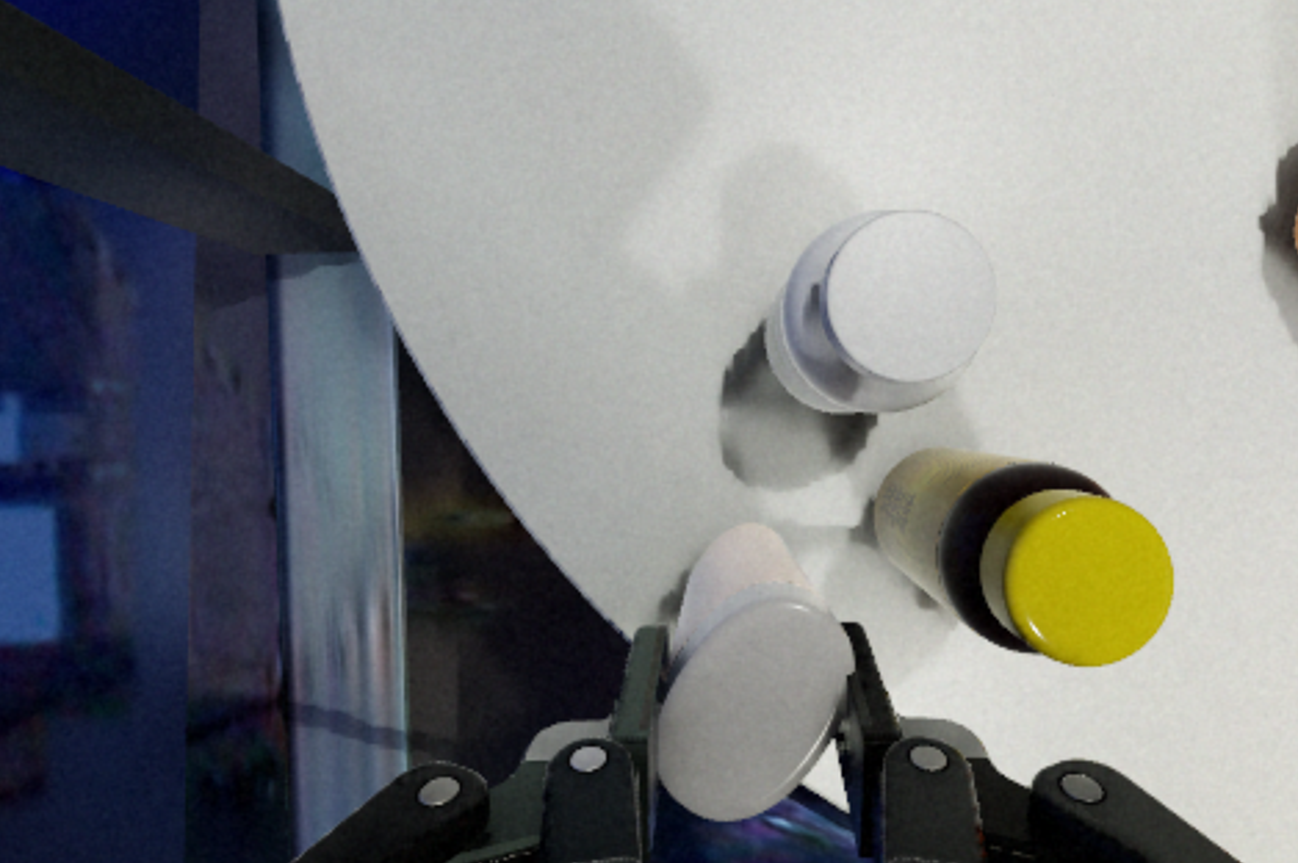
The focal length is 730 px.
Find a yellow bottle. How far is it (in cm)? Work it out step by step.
Position in the image: (953, 515)
Opposite edges: (942, 605), (1014, 456)
Span in pixels = √((1014 − 942)² + (605 − 456)²) = 165 px
Physical span ≈ 4.4 cm
Depth = focal length × physical span ÷ span in pixels = 730 × 4.4 ÷ 165 = 19.5 cm
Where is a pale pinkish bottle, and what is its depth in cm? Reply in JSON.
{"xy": [765, 568], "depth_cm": 15.5}
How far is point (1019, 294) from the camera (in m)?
0.273
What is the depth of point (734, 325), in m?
0.270
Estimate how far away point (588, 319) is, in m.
0.269
